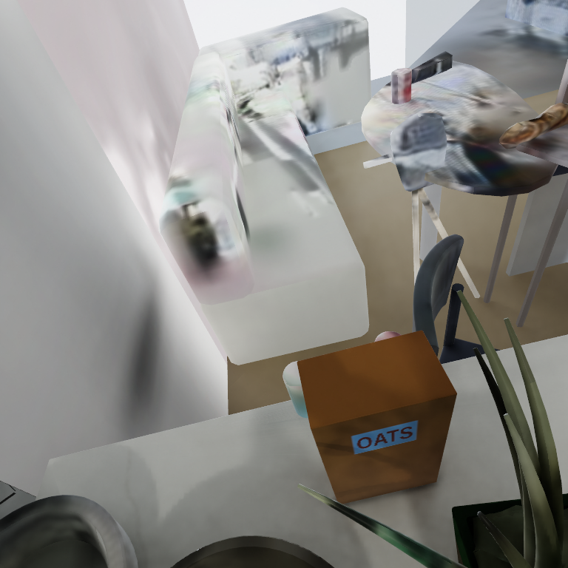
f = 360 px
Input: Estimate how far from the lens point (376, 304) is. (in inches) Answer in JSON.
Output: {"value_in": 71.9}
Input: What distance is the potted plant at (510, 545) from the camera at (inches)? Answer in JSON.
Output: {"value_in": 6.2}
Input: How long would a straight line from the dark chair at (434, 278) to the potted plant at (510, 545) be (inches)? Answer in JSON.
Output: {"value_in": 18.1}
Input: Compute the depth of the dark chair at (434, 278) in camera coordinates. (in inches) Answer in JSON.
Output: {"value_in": 22.7}
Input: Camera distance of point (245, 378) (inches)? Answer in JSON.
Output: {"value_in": 66.2}
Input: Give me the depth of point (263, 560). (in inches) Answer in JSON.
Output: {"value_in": 13.7}
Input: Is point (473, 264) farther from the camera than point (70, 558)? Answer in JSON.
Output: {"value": true}
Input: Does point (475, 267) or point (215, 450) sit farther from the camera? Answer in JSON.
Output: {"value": "point (475, 267)"}
